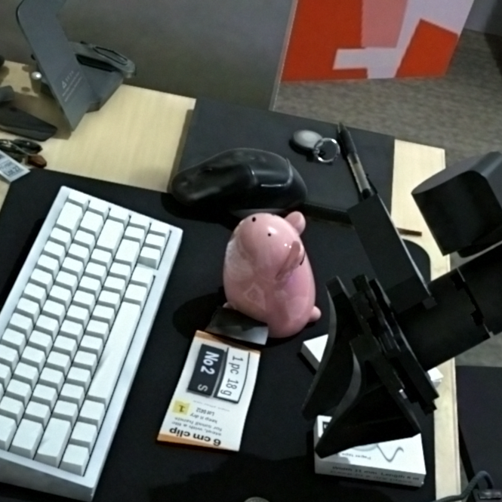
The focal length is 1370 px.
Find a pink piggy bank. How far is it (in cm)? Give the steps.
Pixel: (271, 272)
Edges: (255, 213), (276, 338)
Span in the image = √((276 − 255)² + (338 − 213)²) = 127 px
Real span ≈ 11.3 cm
Distance = focal length × real span / span in the image = 1370 × 11.3 / 127 = 121.9 cm
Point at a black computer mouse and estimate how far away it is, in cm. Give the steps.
Pixel: (269, 188)
Edges: (171, 192), (301, 176)
Span in the image = √((301 − 171)² + (192 − 176)²) = 131 px
Real span ≈ 12.5 cm
Distance = focal length × real span / span in the image = 1370 × 12.5 / 131 = 130.7 cm
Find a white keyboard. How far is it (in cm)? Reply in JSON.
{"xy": [53, 399], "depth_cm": 104.1}
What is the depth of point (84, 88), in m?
1.377
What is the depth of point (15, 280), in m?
1.173
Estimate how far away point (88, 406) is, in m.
1.043
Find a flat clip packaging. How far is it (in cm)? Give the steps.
Pixel: (208, 397)
Edges: (177, 385), (247, 408)
Span in the image = √((247 − 177)² + (408 − 385)²) = 74 px
Real span ≈ 6.0 cm
Distance = focal length × real span / span in the image = 1370 × 6.0 / 74 = 111.1 cm
